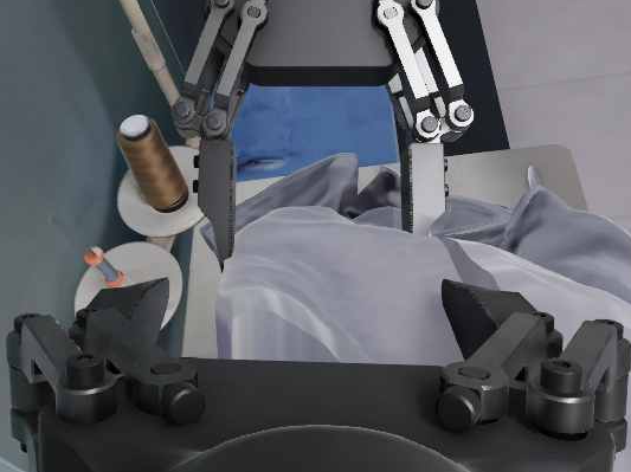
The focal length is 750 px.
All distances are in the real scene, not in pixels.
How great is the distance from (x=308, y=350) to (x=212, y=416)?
85mm

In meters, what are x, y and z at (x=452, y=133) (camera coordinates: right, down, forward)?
(0.052, -0.041, 0.294)

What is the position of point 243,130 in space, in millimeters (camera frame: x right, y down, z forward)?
(-122, -176, 1221)

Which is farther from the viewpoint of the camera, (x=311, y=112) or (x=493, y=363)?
(x=311, y=112)

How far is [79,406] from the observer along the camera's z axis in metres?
0.120

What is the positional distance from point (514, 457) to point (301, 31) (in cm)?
20.6

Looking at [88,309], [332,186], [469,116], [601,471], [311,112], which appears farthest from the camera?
[311,112]

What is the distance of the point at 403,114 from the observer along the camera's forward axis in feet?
0.998

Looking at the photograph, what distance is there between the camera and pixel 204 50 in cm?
27.8

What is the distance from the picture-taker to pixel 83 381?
0.396 feet

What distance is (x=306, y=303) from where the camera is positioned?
232mm

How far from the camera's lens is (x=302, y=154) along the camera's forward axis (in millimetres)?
1173

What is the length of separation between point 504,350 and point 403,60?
0.165 m

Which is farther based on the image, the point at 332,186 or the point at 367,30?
the point at 332,186

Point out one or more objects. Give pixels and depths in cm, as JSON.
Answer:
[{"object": "brown thread cone", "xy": [154, 152], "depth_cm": 79.3}]

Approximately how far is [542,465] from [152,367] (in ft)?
0.207

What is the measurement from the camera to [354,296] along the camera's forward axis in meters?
0.251

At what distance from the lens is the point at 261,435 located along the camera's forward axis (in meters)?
0.098
